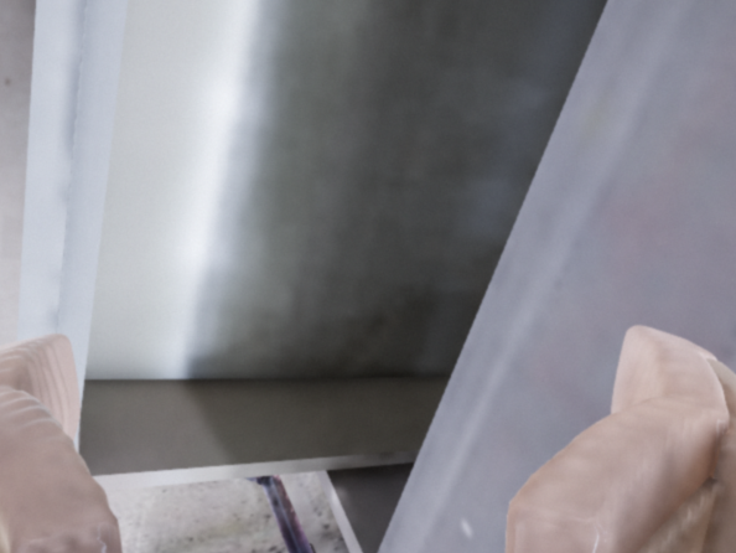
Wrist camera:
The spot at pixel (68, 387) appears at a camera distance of 12.3 centimetres.
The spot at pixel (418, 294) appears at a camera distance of 58.0 centimetres.
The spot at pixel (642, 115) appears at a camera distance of 23.2 centimetres.
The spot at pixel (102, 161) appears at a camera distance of 31.4 centimetres.
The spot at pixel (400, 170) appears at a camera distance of 50.4 centimetres.
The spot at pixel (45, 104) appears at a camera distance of 27.2 centimetres.
